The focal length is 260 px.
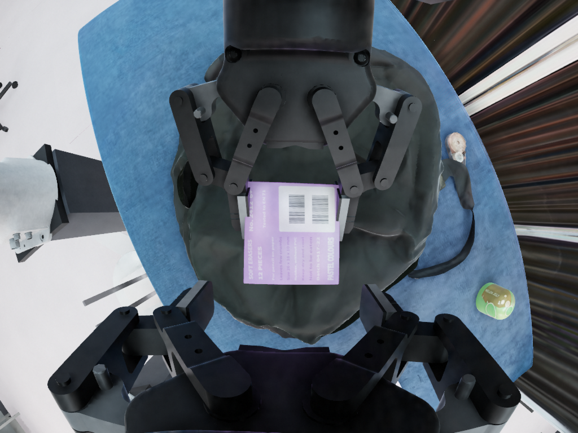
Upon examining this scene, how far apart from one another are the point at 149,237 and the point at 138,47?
34.2 centimetres

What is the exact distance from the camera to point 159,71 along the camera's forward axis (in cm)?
35.7

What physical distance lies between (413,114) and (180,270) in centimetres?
35.6

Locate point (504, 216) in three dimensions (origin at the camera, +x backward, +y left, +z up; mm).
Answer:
(-359, -379, -1)

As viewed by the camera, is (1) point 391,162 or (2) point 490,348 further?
(2) point 490,348

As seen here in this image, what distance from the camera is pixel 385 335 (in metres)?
0.078

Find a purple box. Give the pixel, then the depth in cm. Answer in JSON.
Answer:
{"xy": [289, 238], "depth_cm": 16.9}

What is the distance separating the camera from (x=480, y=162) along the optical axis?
1.172 feet

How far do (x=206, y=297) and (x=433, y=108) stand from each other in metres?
0.335

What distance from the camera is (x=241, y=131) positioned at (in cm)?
34.0

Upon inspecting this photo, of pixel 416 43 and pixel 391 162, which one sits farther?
pixel 416 43

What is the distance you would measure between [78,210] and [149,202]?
192mm

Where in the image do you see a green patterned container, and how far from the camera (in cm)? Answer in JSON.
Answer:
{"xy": [484, 294], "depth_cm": 34.5}

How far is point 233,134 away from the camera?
33.3cm

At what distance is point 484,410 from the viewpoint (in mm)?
45

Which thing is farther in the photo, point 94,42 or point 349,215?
point 94,42

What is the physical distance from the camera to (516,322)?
363 mm

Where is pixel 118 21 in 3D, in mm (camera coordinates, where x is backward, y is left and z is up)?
(-354, 345, 396)

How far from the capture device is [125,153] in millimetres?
360
